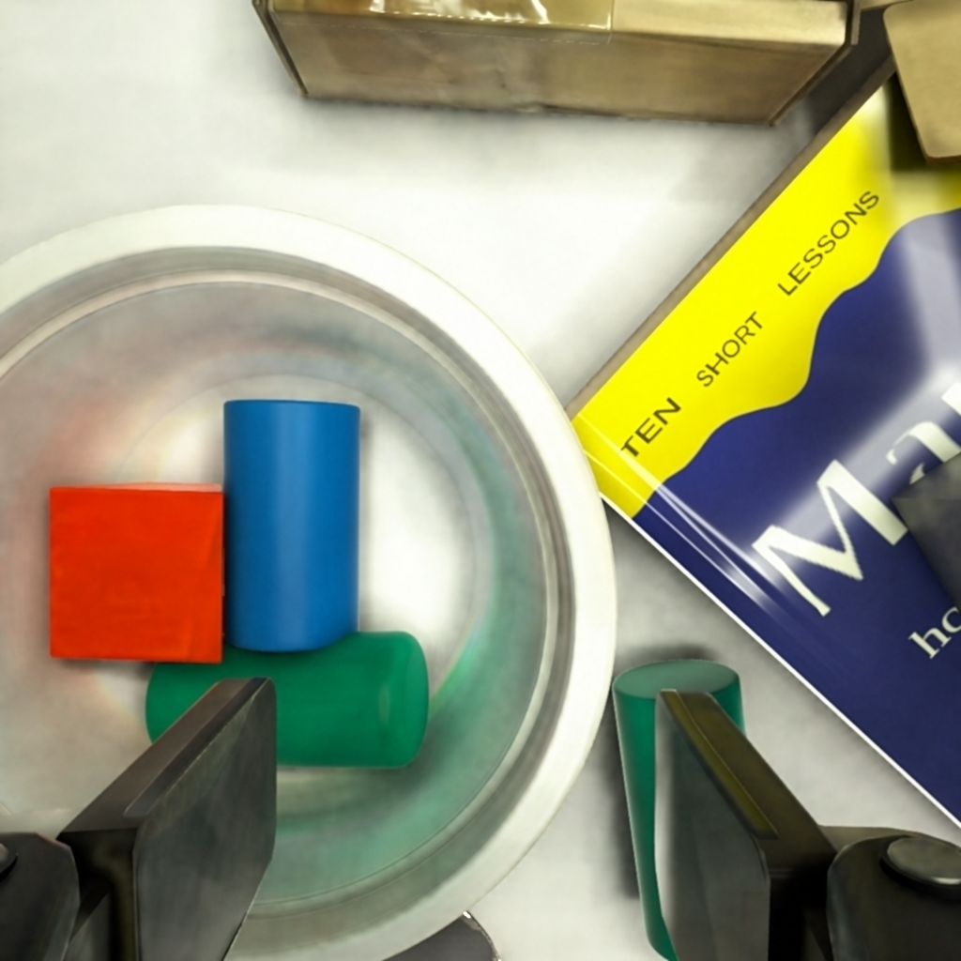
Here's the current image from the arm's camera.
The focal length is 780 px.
<question>Estimate the orange block at (109, 587)'s real width, not how big it looks in the image. Answer in a sentence.</question>
<answer>The orange block at (109, 587) is approximately 4.0 cm in width.</answer>
<question>How much distance separates the camera from the orange block at (109, 587)? Answer in a sentence.</question>
<answer>From the lens, the orange block at (109, 587) is about 18.0 cm away.</answer>
